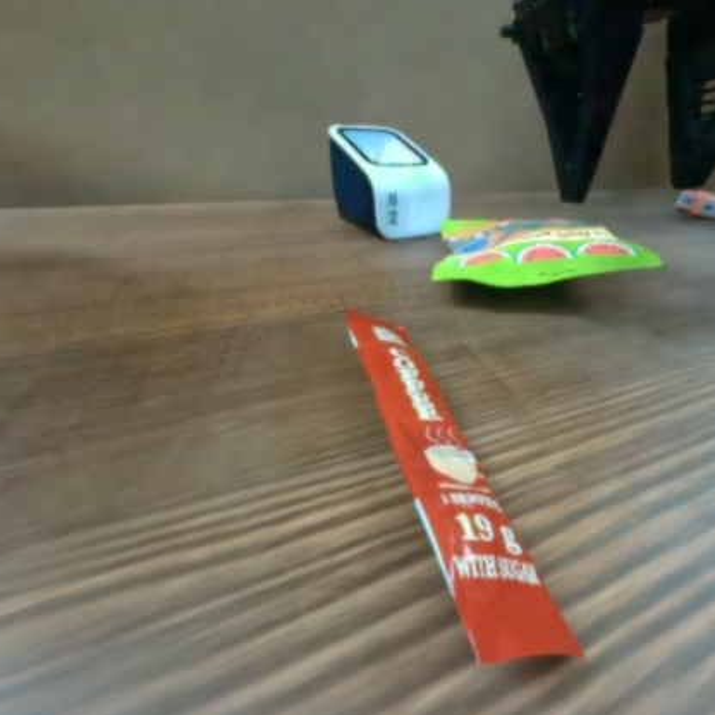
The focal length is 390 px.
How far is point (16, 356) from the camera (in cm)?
18.0
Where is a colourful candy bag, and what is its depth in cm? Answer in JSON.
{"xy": [550, 248], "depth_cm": 25.3}
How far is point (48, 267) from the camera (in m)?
0.279
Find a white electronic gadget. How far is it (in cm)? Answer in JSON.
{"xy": [365, 158], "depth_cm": 36.0}
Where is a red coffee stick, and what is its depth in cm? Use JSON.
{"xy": [478, 549], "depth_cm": 9.0}
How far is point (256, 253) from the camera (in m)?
0.328
